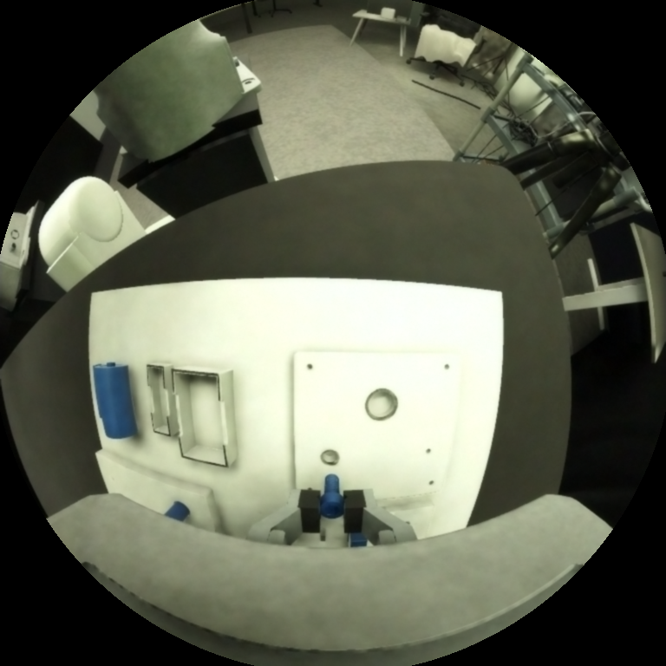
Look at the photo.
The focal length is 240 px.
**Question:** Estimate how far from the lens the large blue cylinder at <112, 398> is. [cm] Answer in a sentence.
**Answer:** It's roughly 12.0 centimeters from the lens.

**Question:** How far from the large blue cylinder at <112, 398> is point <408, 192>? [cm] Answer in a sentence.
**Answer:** My estimate is 28.7 centimeters.

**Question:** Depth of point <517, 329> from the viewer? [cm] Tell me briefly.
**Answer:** 16.0 centimeters.

